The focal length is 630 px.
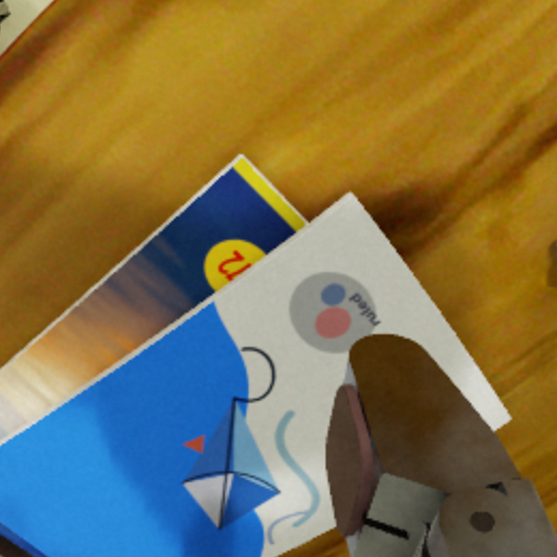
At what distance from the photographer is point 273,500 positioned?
0.364 m

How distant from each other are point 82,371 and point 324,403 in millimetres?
129

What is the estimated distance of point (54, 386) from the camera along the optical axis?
1.040 ft

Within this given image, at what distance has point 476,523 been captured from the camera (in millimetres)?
108

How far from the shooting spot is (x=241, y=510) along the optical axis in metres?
0.366

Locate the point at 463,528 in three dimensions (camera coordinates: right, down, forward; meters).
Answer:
(0.035, 0.046, 0.106)

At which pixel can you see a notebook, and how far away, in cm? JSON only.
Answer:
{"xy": [249, 202], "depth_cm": 28.1}

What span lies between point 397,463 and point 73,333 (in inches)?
8.70

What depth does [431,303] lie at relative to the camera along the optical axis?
0.310 metres

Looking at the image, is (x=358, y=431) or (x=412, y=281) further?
(x=412, y=281)

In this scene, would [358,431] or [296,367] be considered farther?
[296,367]

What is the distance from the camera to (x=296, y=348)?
12.31 inches

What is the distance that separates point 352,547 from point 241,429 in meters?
0.202

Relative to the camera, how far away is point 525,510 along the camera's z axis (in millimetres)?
110

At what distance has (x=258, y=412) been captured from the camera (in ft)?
1.081

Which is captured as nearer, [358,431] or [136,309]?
[358,431]

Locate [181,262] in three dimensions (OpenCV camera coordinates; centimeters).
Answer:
(-4.6, -0.7, 29.0)
